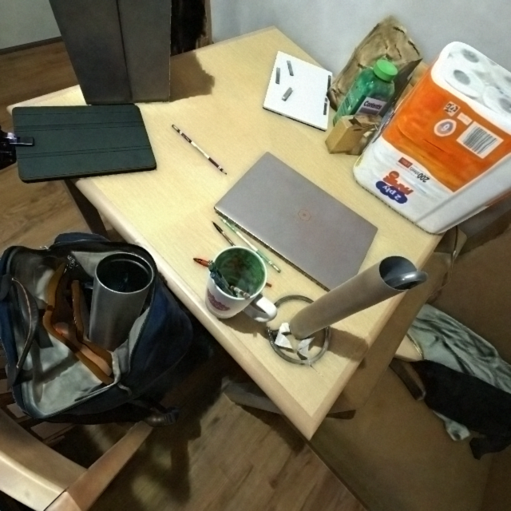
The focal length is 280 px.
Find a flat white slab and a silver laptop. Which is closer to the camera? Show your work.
Flat white slab: pixel (305, 87), depth ≈ 88.2 cm
Silver laptop: pixel (283, 204), depth ≈ 65.3 cm
Compare the depths: 65.3 < 88.2
Closer to the camera: silver laptop
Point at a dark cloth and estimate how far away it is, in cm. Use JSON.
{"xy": [470, 410], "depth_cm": 83.0}
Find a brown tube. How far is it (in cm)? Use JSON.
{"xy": [370, 281], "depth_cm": 30.9}
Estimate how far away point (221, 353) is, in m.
1.231
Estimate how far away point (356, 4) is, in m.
0.812
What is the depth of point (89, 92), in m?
0.621
